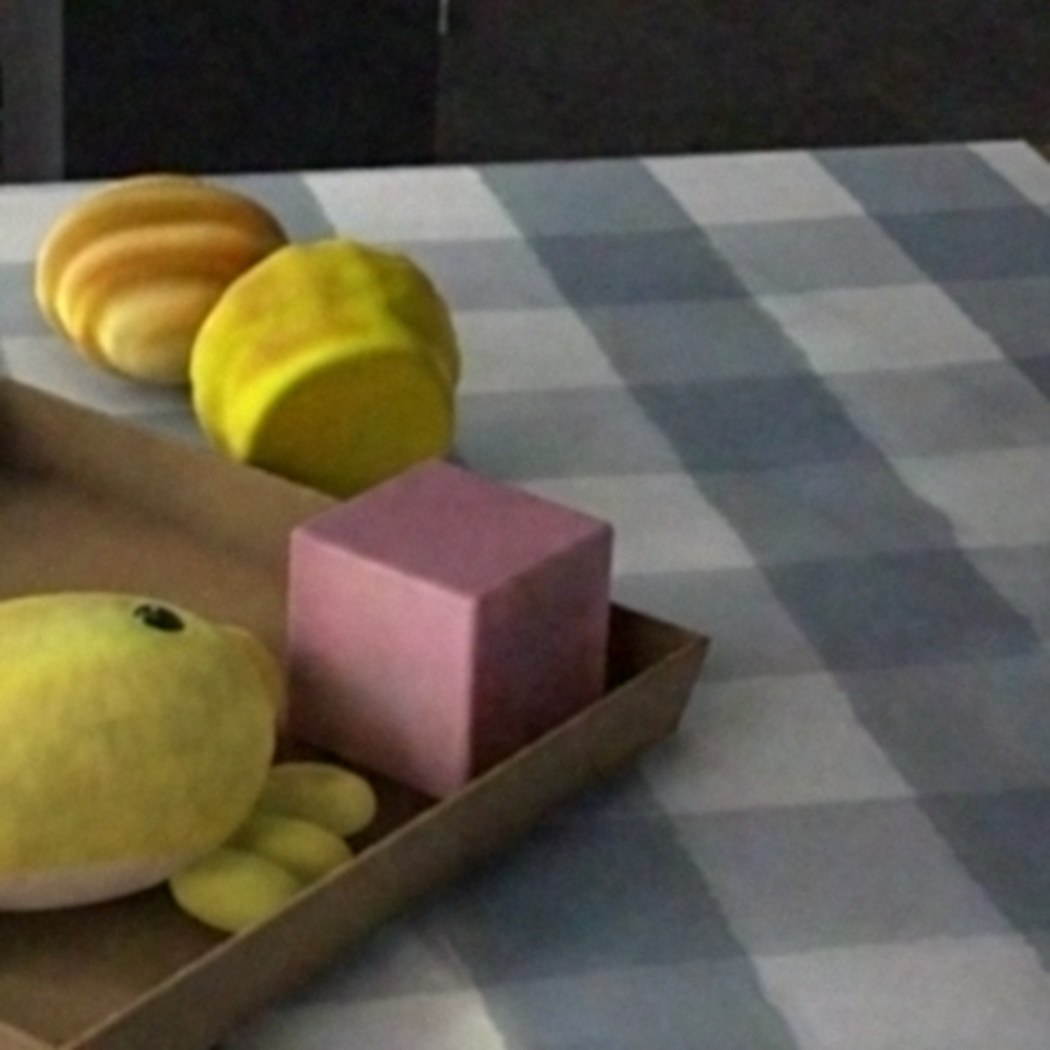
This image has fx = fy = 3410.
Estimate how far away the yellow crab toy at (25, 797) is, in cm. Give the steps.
Actual size: about 5.9 cm
Edge pixels: (8, 601), (35, 907)
Size in pixels = sqrt((35 - 8)^2 + (907 - 601)^2) = 307 px
Distance = focal length * actual size / size in pixels = 3410 * 5.9 / 307 = 65.5 cm
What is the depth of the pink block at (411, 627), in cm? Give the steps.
Actual size: about 6.7 cm
Edge pixels: (289, 618), (605, 642)
Size in pixels = sqrt((605 - 289)^2 + (642 - 618)^2) = 317 px
Distance = focal length * actual size / size in pixels = 3410 * 6.7 / 317 = 72.1 cm
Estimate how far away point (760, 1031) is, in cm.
63.5
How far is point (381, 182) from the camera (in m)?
1.031
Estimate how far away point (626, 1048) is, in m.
0.629
